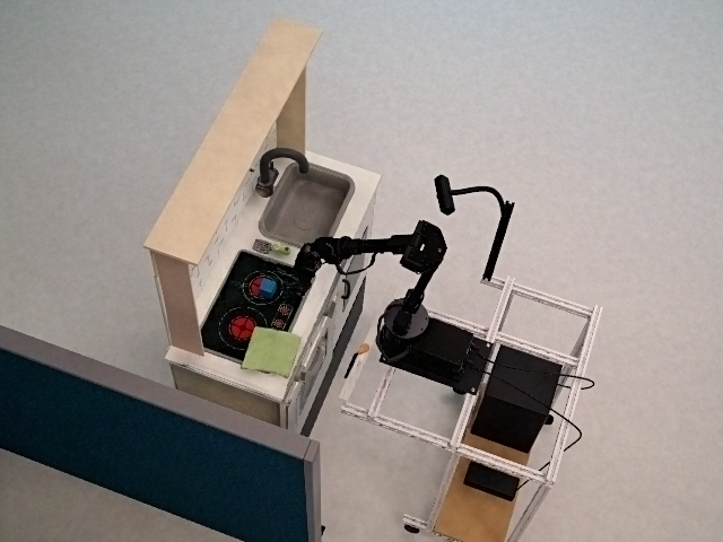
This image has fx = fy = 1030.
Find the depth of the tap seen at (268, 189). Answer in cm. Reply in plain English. I'd say 248 cm.
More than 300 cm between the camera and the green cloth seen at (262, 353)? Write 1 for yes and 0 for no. 0
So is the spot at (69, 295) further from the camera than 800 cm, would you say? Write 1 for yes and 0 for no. 0
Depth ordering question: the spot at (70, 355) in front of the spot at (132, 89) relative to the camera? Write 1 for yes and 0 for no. 1
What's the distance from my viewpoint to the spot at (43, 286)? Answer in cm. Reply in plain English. I'd say 313 cm.
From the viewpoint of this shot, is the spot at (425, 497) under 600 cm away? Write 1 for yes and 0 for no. 1
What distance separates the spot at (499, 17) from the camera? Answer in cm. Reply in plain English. Estimated at 383 cm.
